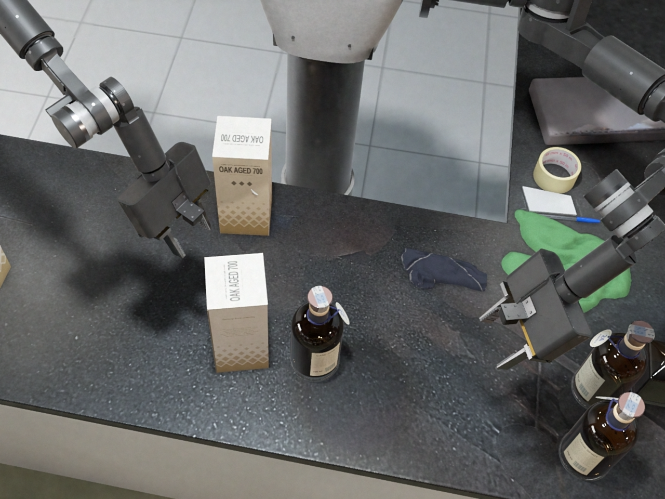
What depth does the camera see the closed gift box @ (229, 332) at? (in m) Round it.
1.4
depth from camera for the dark blue cloth @ (422, 271)
(in m) Round it.
1.7
Need depth of pixel (663, 474) from the camera. (in m) Round it.
1.5
